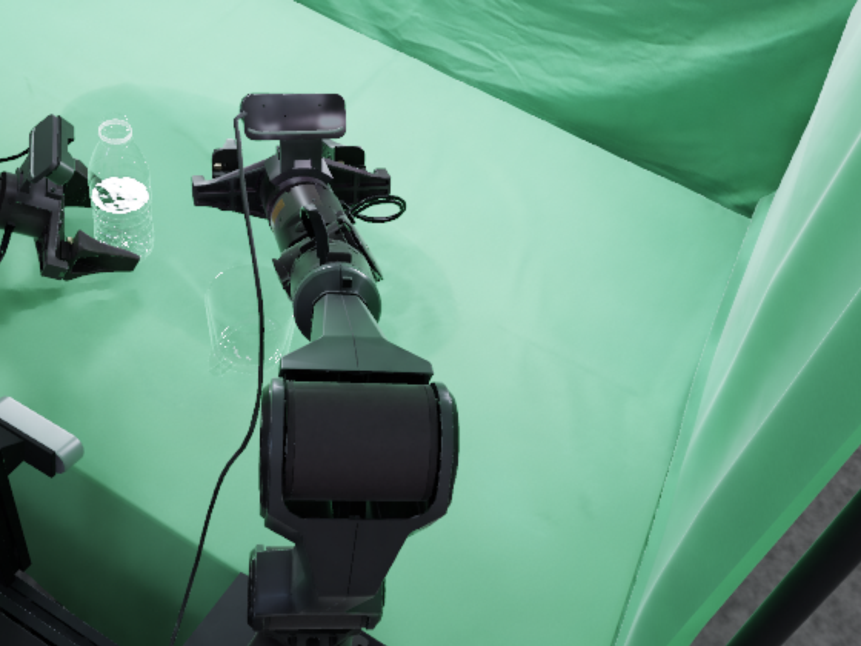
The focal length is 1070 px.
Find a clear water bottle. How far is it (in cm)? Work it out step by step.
Location: (120, 206)
Endpoints: (89, 189), (150, 185)
Apparent size = sqrt((150 - 89)**2 + (189 - 185)**2) = 61 px
True size ~ 5.9 cm
Depth = focal length * true size / apparent size = 1070 * 5.9 / 61 = 103.5 cm
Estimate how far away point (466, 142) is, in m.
1.366
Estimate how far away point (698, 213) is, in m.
1.354
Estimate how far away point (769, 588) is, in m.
1.897
